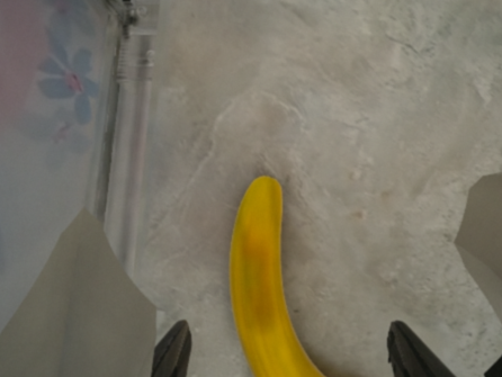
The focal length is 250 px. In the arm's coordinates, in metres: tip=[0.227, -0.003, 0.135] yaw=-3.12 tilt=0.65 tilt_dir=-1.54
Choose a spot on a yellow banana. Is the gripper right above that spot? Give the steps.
Yellow banana: pixel (266, 332)
Going straight down, the gripper lands at: (288, 291)
Error right in the picture ≈ -0.013 m
Error up in the picture ≈ -0.014 m
Picture right, in the arm's axes = (cos(yaw), sin(yaw)) = (cos(-3.12), sin(-3.12)) = (-1.000, -0.022)
Picture up, in the arm's axes = (-sin(yaw), cos(yaw)) = (0.022, -1.000)
Move = error right × picture right + error up × picture up = -0.013 × (-1.000, -0.022) + (-0.014) × (0.022, -1.000) = (0.013, 0.014) m
New position = tip + move = (0.227, -0.003) + (0.013, 0.014) = (0.240, 0.011) m
Length of the move = √(0.013² + 0.014²) = 0.019 m
Lined up (within 0.02 m)? 0.019 < 0.02, so yes
